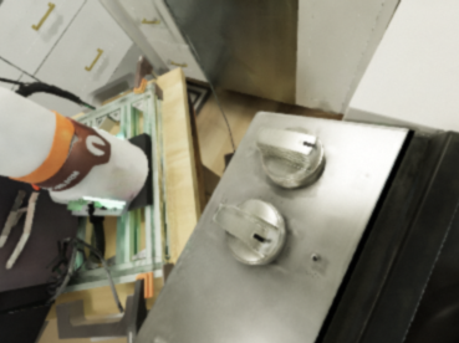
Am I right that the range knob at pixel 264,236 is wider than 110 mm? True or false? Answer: false
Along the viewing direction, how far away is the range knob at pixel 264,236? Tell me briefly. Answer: Approximately 118 mm.
